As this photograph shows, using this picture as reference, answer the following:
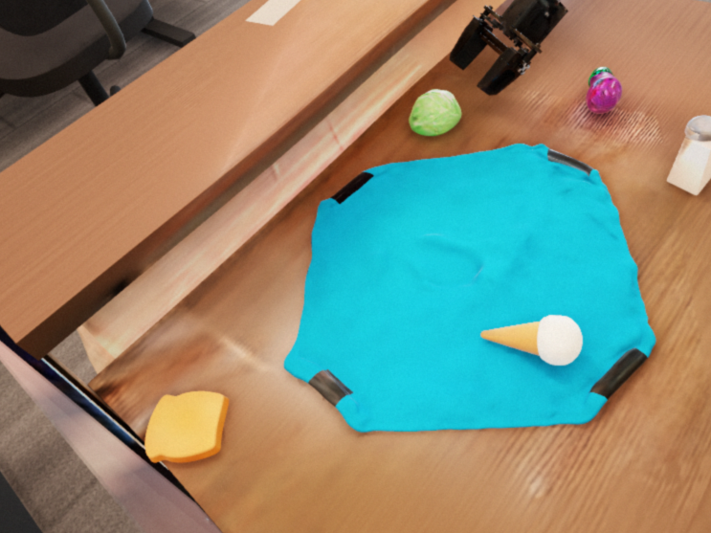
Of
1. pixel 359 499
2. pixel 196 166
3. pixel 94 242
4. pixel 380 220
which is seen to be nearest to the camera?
pixel 359 499

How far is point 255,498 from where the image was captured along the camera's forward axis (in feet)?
1.40

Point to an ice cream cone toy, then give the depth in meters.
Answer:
(556, 333), 0.413 meters

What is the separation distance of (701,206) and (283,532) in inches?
17.86

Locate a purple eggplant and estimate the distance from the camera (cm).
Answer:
[607,83], 57.5 cm

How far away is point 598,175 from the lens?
0.54 meters

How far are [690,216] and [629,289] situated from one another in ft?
0.36

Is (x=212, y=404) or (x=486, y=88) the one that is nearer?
(x=212, y=404)

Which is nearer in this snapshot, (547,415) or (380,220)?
(547,415)

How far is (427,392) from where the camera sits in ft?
1.45

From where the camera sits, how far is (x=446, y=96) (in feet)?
2.05

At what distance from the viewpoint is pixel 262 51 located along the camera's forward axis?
1.873 ft

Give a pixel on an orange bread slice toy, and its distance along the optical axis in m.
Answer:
[170, 433], 0.463 m

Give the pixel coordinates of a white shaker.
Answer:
(690, 163)

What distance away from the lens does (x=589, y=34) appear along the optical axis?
2.260 feet

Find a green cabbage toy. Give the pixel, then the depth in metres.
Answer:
(429, 117), 0.620 metres

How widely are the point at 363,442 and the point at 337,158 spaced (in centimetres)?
33.4

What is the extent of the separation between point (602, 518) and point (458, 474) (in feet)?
0.32

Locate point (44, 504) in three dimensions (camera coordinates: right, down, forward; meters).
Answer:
(-0.671, 0.515, 1.248)

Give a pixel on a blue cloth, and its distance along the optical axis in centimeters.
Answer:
(433, 253), 52.9 centimeters

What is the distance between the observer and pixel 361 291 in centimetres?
51.9

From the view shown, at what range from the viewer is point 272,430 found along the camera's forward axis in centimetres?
45.8

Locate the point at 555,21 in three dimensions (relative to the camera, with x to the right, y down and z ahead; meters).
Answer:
(0.206, -0.252, 0.563)
